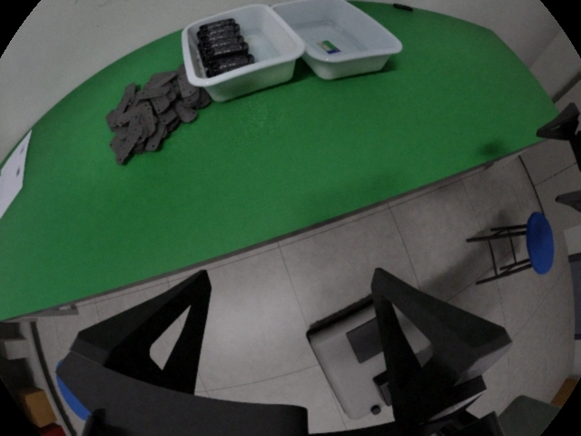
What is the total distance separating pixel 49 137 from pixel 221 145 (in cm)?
65.2

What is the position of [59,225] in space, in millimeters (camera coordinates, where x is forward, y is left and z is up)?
(320, 511, -17)

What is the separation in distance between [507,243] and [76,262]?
2.047m

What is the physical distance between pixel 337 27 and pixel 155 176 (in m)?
0.573

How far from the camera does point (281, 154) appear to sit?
0.350m

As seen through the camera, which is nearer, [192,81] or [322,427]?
[192,81]

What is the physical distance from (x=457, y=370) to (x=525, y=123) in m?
0.856

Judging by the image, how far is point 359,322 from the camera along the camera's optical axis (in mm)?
783

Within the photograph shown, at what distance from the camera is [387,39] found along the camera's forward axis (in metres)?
0.349

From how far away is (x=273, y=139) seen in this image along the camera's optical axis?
14.08 inches

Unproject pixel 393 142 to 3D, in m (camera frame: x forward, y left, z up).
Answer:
(0.359, -0.181, 0.133)

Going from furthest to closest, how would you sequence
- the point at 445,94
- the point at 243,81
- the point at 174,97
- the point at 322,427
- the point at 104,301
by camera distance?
the point at 104,301, the point at 322,427, the point at 445,94, the point at 174,97, the point at 243,81

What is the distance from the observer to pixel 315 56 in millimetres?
322

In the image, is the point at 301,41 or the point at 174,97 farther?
the point at 174,97

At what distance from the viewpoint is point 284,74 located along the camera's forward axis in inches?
14.15

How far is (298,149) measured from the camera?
353mm

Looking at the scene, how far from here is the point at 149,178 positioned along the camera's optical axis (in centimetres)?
34.2
